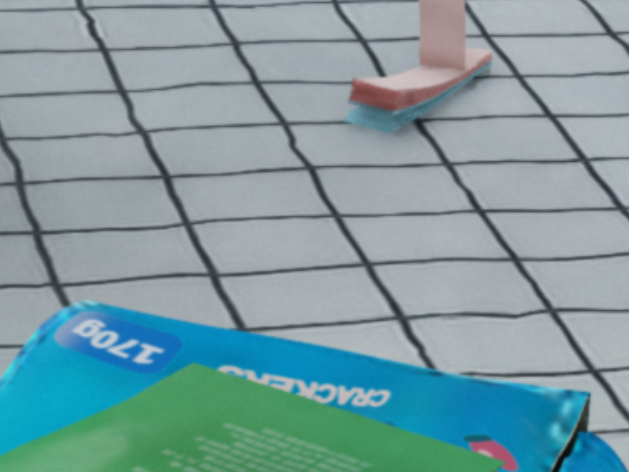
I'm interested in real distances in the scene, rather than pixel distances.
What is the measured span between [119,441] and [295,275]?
0.735 feet

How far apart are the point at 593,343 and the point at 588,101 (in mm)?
198

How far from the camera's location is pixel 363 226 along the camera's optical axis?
971mm

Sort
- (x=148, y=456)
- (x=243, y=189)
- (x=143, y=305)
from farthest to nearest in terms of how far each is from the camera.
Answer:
(x=243, y=189) → (x=143, y=305) → (x=148, y=456)

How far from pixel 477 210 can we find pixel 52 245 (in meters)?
0.138

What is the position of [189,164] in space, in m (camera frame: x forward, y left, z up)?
(1.009, 0.040, 0.023)

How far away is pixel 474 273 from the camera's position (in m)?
0.941

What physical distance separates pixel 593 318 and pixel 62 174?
18.4 cm

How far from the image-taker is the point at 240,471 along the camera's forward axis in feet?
2.309

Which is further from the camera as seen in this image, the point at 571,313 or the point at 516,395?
the point at 571,313

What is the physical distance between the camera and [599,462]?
0.766m

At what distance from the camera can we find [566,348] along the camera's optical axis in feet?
2.950

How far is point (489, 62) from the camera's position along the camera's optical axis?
110.2cm

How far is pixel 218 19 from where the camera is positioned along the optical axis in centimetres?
113.3

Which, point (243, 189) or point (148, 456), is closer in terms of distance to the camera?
point (148, 456)

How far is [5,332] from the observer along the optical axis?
888 millimetres

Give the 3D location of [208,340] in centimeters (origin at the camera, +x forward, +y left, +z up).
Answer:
(78.0, 2.7, -2.6)
